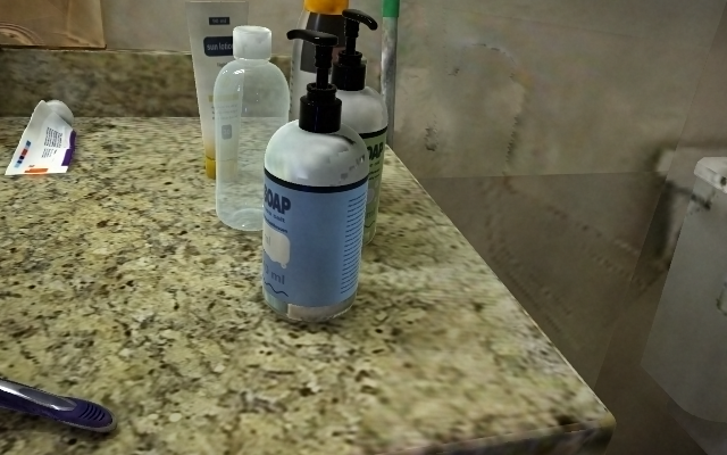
Operator: From the camera, how far is the purple razor at (30,399), in cm?
Robot: 31.9 cm
Operator: is the blue soap bottle at (319,216) nearer to camera compared to the white toothpaste tube at (52,122)
Robot: yes
Operator: what's the real distance the blue soap bottle at (319,216) to the purple razor at (30,399)
(in cm)
Robot: 18.2 cm
